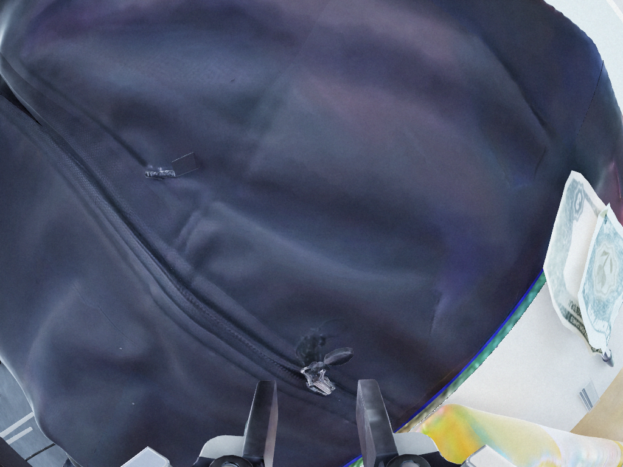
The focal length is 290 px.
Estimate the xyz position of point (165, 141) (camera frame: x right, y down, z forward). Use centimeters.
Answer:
(-5.6, -3.5, 9.7)

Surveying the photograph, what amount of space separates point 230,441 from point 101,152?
132 millimetres

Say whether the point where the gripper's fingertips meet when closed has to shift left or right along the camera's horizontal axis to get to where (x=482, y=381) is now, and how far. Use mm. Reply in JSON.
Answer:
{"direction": "right", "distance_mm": 87}

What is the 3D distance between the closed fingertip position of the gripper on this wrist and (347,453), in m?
0.084

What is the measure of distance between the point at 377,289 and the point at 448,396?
7.6 centimetres

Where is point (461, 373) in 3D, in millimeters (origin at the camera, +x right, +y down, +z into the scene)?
(78, 73, 124)

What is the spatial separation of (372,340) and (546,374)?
4.94 inches

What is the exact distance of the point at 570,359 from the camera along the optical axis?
0.396ft

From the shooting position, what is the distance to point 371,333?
0.120 metres

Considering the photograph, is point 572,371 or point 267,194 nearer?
point 267,194

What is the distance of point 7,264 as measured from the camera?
0.112m

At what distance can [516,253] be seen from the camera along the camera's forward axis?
10.9 cm

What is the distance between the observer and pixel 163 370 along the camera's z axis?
0.401ft

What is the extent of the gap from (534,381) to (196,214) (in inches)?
8.14

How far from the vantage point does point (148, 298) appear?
107 mm

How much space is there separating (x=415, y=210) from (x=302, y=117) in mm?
51

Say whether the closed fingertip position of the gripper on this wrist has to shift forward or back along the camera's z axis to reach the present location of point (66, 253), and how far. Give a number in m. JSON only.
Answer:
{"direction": "forward", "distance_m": 0.018}

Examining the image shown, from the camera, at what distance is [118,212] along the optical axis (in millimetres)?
108

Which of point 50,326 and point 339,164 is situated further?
point 50,326

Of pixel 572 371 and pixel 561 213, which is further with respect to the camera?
pixel 572 371

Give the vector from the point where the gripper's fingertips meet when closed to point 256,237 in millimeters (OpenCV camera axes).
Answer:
(-23, -62, 13)

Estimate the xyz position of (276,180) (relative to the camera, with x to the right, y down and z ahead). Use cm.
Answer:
(-1.2, -1.8, 9.6)

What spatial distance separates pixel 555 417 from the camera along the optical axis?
13.4 cm

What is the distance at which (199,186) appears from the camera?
106 mm
